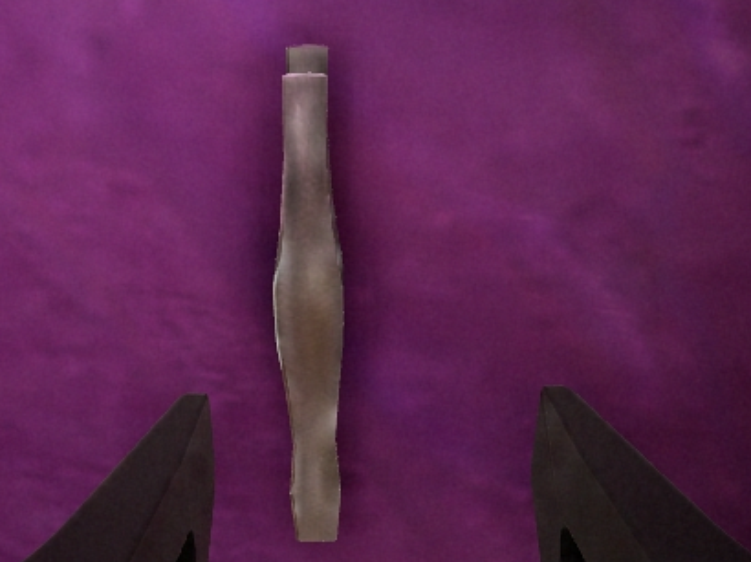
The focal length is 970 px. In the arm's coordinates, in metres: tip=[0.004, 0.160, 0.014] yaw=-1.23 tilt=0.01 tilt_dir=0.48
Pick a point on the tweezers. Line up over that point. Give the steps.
Tweezers: pixel (312, 429)
Going straight down, the gripper lands at: (368, 311)
Gap right in the image: about -0.009 m
Gap up in the image: about -0.018 m
Image right, in the arm's axes = (cos(yaw), sin(yaw)) = (cos(-1.23), sin(-1.23)) = (0.334, -0.942)
Image up, in the arm's axes = (-sin(yaw), cos(yaw)) = (0.942, 0.334)
Move = gap right * image right + gap up * image up = -0.009 * (0.334, -0.942) + (-0.018) * (0.942, 0.334) = (-0.020, 0.002) m
New position = tip + move = (0.004, 0.160) + (-0.020, 0.002) = (-0.016, 0.162) m
Length of the move = sqrt((-0.020)^2 + 0.002^2) = 0.02010 m
Lined up before moving (within 0.02 m)? 0.02010 >= 0.02, so no
